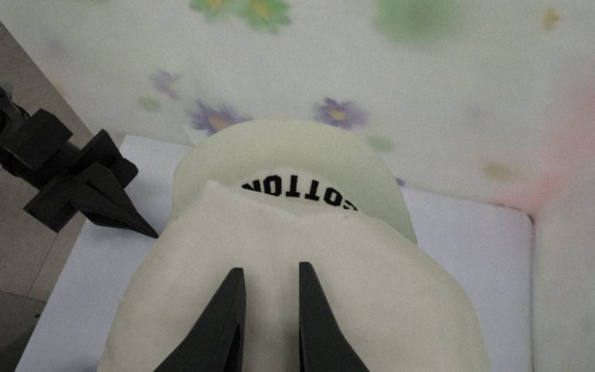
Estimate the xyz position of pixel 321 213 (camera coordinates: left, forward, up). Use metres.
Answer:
(-0.008, 0.148, -0.009)

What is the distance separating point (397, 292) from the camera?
14.5cm

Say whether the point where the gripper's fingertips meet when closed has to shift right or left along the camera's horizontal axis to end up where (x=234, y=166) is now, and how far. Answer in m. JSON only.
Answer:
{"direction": "left", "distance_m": 0.033}

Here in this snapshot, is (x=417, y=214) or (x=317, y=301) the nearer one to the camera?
(x=317, y=301)

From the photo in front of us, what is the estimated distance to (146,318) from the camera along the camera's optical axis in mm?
143

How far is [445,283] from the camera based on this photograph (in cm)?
15.8

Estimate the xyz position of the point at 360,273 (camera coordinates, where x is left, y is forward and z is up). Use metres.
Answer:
(-0.021, 0.145, -0.028)

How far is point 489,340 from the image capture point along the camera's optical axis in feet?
1.72

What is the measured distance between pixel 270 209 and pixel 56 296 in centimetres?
52.2

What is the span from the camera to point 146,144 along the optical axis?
655 mm

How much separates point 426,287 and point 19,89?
6.168 feet

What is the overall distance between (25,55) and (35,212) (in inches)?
64.49

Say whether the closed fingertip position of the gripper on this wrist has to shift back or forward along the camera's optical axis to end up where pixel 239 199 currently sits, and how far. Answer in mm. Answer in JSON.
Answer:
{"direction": "forward", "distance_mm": 23}

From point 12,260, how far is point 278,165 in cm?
140.7

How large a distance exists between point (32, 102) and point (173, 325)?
177.3 cm

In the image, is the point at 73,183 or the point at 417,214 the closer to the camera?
the point at 73,183

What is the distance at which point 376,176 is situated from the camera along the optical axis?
29.5 centimetres

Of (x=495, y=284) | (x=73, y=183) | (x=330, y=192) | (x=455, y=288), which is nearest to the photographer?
(x=455, y=288)

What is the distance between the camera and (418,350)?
139 mm

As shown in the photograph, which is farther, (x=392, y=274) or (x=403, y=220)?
(x=403, y=220)

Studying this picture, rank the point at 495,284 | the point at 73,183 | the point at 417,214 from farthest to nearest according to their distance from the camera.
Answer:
the point at 417,214, the point at 495,284, the point at 73,183

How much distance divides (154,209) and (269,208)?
497 mm

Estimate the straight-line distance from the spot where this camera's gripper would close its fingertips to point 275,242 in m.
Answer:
0.02

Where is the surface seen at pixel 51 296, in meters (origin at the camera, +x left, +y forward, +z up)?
(0.310, 0.559, -0.139)

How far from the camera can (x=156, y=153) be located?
648 millimetres

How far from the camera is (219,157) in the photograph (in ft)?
0.97

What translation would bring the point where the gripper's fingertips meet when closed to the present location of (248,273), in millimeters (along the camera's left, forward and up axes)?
(9, 17, -2)
